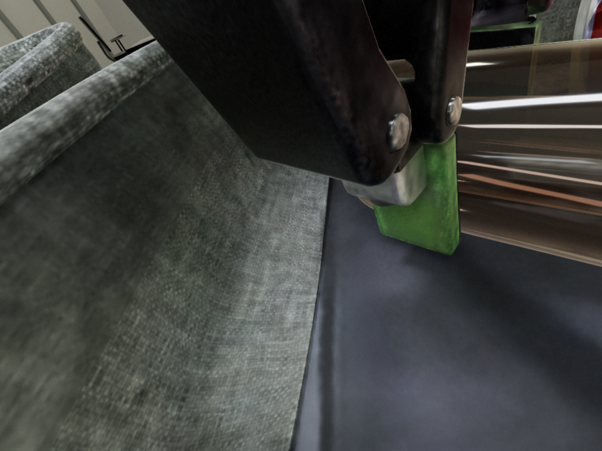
(1) Please tell me the depth of the spot at (119, 246) as seen from the camera. In m, please. Answer in a sentence.
Solution: The camera is separated from the spot at (119, 246) by 0.083 meters.
(2) Quick check: how far is the spot at (594, 3) from the spot at (119, 246), in m? Answer in a sentence.
Solution: The spot at (594, 3) and the spot at (119, 246) sit about 0.159 meters from each other.
(3) Please tell me whether the spot at (264, 225) or the spot at (264, 31) is farther from the camera. Answer in a sentence.
Solution: In terms of distance to the camera, between the spot at (264, 225) and the spot at (264, 31) the larger belongs to the spot at (264, 225).
(4) Does the spot at (594, 3) fall at a range of less than 0.06 meters from the camera?
Solution: nope
(5) How far away does the spot at (227, 374) sit from the point where this was shot, in m? Answer in a sentence.
Solution: The picture puts the spot at (227, 374) at a depth of 0.098 meters.
(6) Depth of the spot at (135, 116) from the viewer, in m? Answer in a sentence.
Solution: The spot at (135, 116) appears at a camera distance of 0.096 meters.
